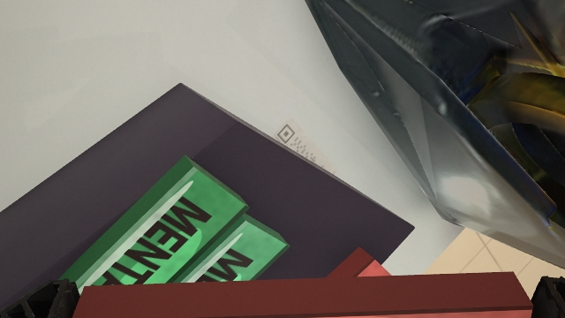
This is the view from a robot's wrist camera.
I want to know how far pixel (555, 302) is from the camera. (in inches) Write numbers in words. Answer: four inches
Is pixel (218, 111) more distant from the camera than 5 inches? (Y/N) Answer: Y
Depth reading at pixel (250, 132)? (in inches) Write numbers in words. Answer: seven inches
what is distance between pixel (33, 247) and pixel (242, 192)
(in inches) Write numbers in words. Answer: three inches
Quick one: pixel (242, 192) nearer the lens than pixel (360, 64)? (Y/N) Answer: Y
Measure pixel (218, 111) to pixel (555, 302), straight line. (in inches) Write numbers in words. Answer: five inches
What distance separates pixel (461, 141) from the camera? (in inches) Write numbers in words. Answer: seven inches
